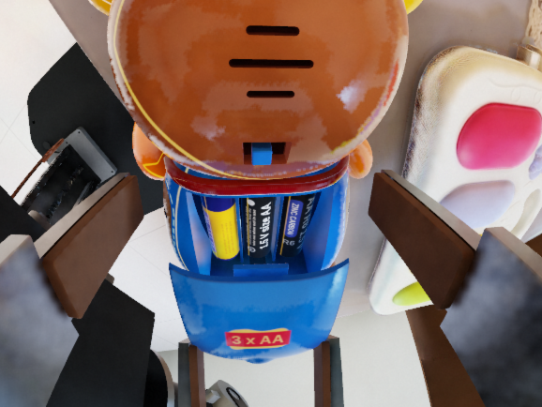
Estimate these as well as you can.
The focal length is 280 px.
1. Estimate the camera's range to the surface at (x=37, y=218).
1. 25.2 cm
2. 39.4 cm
1
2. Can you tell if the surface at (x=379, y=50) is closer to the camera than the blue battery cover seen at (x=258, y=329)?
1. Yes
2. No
1
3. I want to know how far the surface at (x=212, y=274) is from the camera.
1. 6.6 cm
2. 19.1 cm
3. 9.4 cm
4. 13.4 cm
4
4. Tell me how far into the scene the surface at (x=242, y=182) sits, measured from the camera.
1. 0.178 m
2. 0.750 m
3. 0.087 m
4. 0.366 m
3
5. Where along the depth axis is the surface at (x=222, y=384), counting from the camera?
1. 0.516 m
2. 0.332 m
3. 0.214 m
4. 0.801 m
1
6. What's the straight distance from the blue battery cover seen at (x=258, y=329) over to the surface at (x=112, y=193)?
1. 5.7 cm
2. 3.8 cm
1
